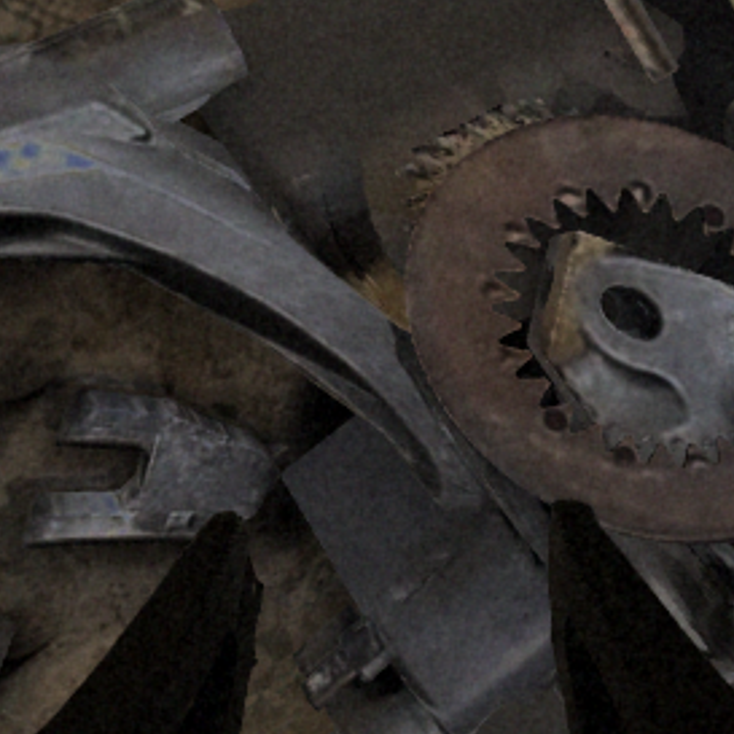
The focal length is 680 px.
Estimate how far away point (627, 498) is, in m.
0.15
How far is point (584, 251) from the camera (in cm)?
15.4
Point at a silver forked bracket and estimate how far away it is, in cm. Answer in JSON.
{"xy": [189, 442], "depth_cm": 30.0}
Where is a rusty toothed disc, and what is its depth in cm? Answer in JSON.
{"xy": [444, 294], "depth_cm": 15.3}
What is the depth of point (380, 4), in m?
0.23
